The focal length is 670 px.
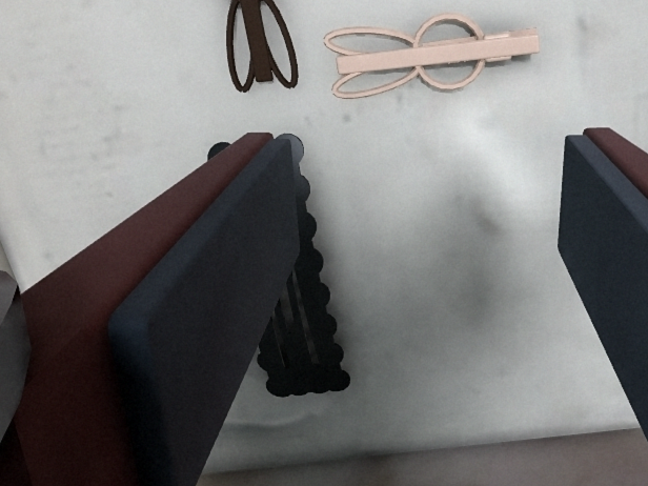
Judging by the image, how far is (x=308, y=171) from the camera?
19.5 cm

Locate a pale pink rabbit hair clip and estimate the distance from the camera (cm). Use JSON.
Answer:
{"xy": [452, 54], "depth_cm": 17.0}

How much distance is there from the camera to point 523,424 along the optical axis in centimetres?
21.8

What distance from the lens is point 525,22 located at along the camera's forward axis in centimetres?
17.1

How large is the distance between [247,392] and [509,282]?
0.09 m

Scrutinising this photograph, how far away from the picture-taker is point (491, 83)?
178mm

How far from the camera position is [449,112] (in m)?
0.18

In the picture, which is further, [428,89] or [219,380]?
[428,89]

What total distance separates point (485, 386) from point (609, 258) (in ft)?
0.48

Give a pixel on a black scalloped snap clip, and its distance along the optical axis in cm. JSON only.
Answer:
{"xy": [299, 375], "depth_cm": 21.8}

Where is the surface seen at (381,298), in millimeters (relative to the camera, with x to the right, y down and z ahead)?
(18, 17, 207)

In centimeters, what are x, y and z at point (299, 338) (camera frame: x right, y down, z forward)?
(-0.7, 2.9, 21.0)

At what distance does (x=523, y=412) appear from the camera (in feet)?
0.71

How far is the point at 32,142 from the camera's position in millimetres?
204

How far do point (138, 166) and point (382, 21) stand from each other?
81mm

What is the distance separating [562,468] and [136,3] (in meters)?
0.18

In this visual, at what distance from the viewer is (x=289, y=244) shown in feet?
0.35

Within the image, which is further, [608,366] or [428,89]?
[608,366]

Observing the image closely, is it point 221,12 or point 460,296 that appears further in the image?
point 460,296
